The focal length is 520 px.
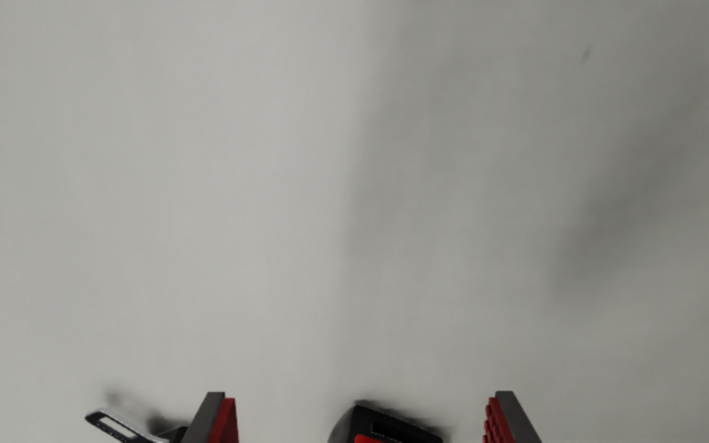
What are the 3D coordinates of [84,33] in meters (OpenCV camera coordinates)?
(-0.082, -0.057, 0.160)

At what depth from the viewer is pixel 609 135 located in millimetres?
154

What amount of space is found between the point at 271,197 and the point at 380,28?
7.3 centimetres

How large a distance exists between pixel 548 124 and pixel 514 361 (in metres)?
0.115

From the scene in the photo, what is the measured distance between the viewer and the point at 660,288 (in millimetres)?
187

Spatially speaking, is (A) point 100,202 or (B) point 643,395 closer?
(A) point 100,202

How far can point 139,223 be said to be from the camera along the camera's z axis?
208 mm

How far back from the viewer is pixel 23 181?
0.204 m

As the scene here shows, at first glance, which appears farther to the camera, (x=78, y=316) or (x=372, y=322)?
(x=78, y=316)

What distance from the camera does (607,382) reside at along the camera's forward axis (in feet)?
0.738

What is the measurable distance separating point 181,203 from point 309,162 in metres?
0.056

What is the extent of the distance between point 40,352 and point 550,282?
265 millimetres

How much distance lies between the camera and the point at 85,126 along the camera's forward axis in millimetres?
182

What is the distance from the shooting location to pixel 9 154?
19.6 cm

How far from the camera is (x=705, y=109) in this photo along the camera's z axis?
14.4cm

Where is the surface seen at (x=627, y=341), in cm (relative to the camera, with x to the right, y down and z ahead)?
(10.8, 4.8, 20.7)

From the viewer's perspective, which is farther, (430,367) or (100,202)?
(430,367)

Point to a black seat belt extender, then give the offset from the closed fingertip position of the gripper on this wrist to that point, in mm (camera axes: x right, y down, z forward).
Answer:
(180, 434), offset (-102, 67, 147)
